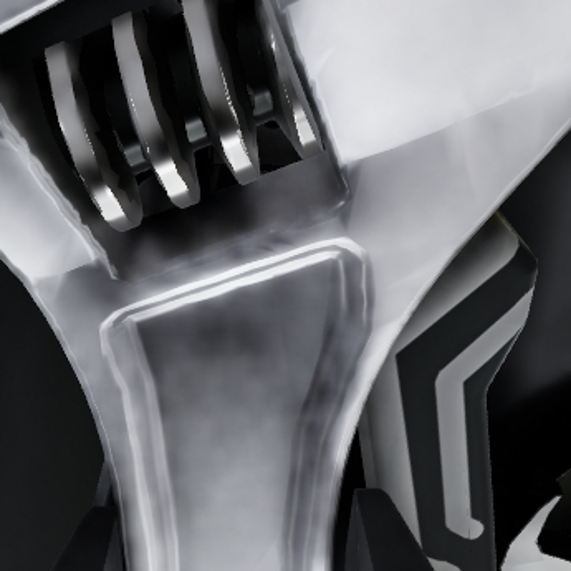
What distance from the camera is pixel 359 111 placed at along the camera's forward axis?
6.8 cm

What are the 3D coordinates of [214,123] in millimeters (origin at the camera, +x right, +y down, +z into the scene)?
(-5, -11, 66)

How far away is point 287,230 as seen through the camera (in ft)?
0.243

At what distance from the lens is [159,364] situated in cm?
8.3

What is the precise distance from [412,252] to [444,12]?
0.065ft

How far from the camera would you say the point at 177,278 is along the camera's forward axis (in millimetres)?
76

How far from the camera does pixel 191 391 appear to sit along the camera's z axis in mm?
85

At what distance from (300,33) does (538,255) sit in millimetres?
77

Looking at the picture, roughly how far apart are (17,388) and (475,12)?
9.9cm

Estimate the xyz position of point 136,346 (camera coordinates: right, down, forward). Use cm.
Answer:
(-1.3, 0.5, 8.1)

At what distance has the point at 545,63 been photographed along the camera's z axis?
0.222 ft

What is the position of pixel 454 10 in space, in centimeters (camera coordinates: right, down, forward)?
(1.1, -1.8, 6.3)

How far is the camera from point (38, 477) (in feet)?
0.496

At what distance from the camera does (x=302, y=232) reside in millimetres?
74

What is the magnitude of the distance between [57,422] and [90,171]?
0.086m

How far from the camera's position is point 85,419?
0.475 ft

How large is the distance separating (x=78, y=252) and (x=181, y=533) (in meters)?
0.035
